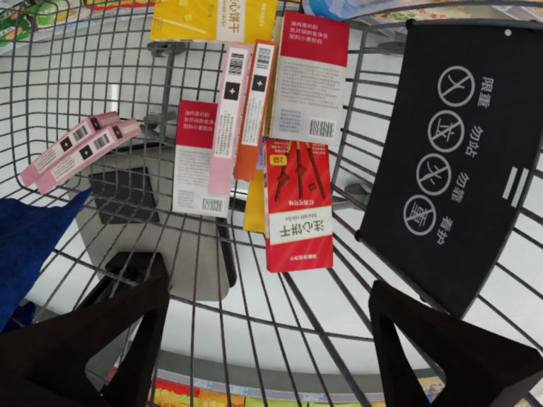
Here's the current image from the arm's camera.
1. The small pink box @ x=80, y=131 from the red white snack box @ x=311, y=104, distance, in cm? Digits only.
27.7
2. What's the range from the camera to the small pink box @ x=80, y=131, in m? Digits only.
0.272
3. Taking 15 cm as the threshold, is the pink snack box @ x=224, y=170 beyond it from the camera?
Yes.
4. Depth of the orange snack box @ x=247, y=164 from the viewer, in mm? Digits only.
307
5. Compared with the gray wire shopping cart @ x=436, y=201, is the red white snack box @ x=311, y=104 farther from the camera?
Yes.
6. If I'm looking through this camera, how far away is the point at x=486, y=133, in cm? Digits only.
15.8
